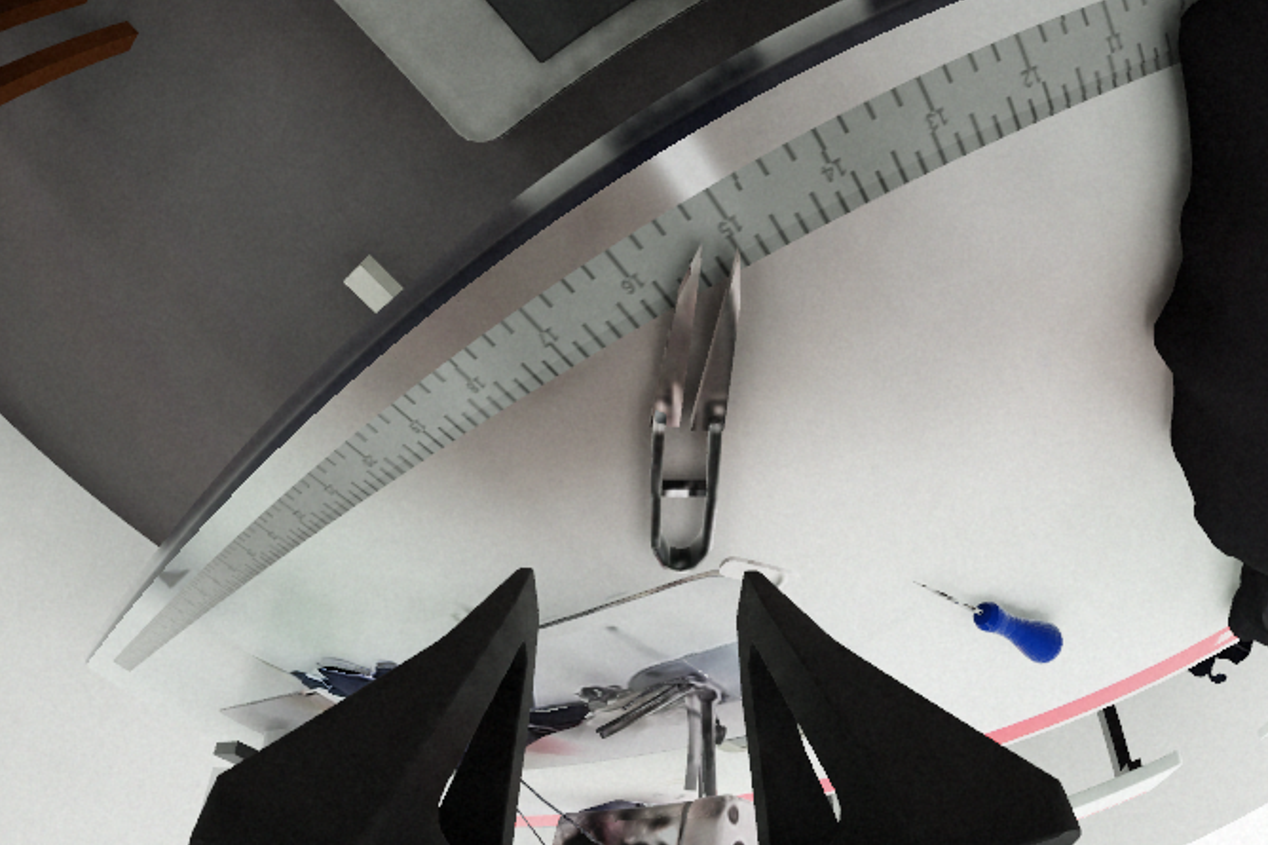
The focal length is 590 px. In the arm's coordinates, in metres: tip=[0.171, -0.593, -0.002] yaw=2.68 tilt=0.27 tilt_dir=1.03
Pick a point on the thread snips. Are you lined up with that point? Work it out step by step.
Thread snips: at (667, 394)
Going straight down, the gripper lands at: (644, 410)
Error right in the image ≈ 0.005 m
Error up in the image ≈ 0.009 m
Image right, in the arm's axes = (cos(yaw), sin(yaw)) = (cos(2.68), sin(2.68)) = (-0.895, 0.445)
Image up, in the arm's axes = (-sin(yaw), cos(yaw)) = (-0.445, -0.895)
Move = error right * image right + error up * image up = 0.005 * (-0.895, 0.445) + 0.009 * (-0.445, -0.895) = (-0.008, -0.006) m
Target = tip + move = (0.171, -0.593) + (-0.008, -0.006) = (0.163, -0.599) m
Length of the move = sqrt((-0.008)^2 + (-0.006)^2) = 0.010 m
Lined up (within 0.02 m)? 0.010 < 0.02, so yes
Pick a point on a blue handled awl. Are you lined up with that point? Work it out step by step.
Blue handled awl: at (1043, 644)
Going straight down, the gripper lands at: (644, 410)
Error right in the image ≈ 0.192 m
Error up in the image ≈ -0.117 m
Image right, in the arm's axes = (cos(yaw), sin(yaw)) = (cos(2.68), sin(2.68)) = (-0.895, 0.445)
Image up, in the arm's axes = (-sin(yaw), cos(yaw)) = (-0.445, -0.895)
Move = error right * image right + error up * image up = 0.192 * (-0.895, 0.445) + (-0.117) * (-0.445, -0.895) = (-0.120, 0.190) m
Target = tip + move = (0.171, -0.593) + (-0.120, 0.190) = (0.051, -0.403) m
Length of the move = sqrt((-0.120)^2 + 0.190^2) = 0.225 m
Lined up (within 0.02 m)? 0.225 >= 0.02, so no
